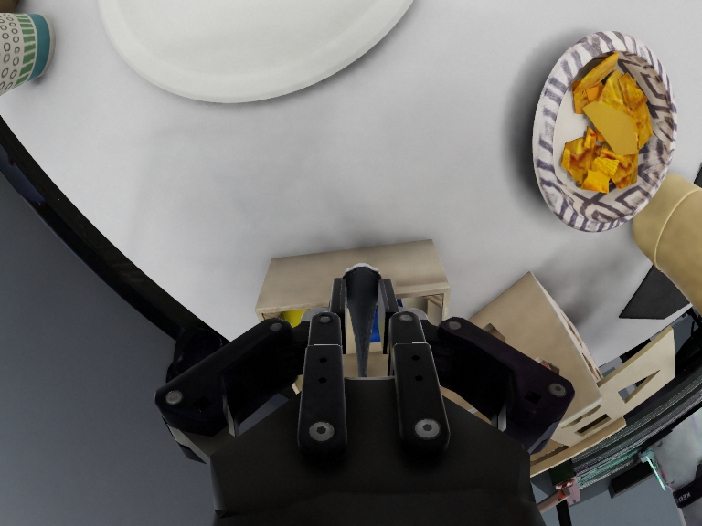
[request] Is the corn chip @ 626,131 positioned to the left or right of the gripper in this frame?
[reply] Right
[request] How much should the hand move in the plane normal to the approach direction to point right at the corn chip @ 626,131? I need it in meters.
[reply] Right 0.208 meters and up 0.108 meters
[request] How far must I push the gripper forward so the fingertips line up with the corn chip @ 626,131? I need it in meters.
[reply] 0.047 meters
